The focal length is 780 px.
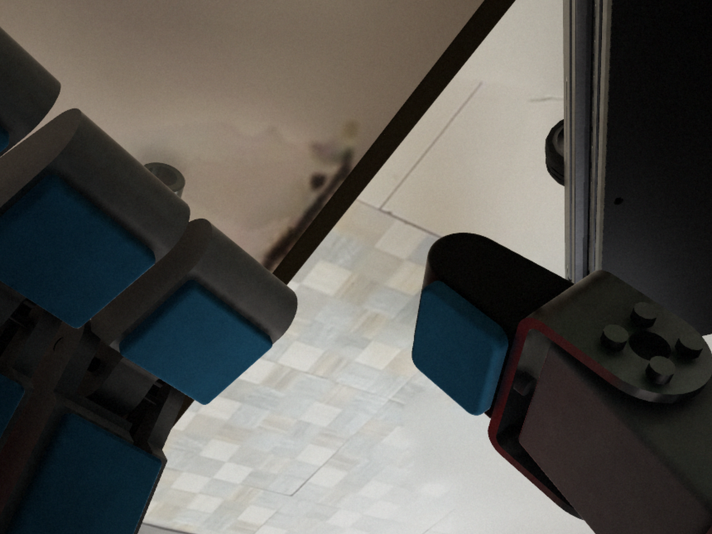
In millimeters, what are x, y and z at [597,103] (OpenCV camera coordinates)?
(233, -157, 750)

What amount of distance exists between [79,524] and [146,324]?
0.116ft

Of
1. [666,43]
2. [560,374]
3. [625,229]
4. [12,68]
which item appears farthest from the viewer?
[625,229]

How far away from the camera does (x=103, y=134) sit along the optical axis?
4.74 inches

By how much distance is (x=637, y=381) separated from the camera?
11.4 cm

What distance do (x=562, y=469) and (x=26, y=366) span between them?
9.2cm

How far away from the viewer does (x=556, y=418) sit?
0.423ft

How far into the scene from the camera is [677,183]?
0.794m

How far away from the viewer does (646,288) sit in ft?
2.952

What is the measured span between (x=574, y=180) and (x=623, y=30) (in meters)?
0.260

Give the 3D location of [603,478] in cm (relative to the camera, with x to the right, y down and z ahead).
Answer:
(3.9, 3.3, 12.2)

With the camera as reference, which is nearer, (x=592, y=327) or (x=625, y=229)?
(x=592, y=327)

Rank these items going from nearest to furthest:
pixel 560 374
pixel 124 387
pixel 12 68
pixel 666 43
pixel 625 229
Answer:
pixel 12 68 → pixel 560 374 → pixel 124 387 → pixel 666 43 → pixel 625 229

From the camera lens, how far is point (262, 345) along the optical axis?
0.145 m

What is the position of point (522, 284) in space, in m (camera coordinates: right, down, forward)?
(0.029, 0.003, 0.137)

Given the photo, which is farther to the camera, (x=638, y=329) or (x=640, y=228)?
(x=640, y=228)

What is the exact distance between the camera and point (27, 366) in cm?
13.3

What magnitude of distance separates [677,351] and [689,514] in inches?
0.95

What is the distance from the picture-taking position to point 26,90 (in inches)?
4.14

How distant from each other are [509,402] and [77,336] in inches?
3.11

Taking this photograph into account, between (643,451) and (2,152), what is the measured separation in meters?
0.100

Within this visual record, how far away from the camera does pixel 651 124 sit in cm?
73.8

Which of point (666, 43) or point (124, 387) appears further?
point (666, 43)
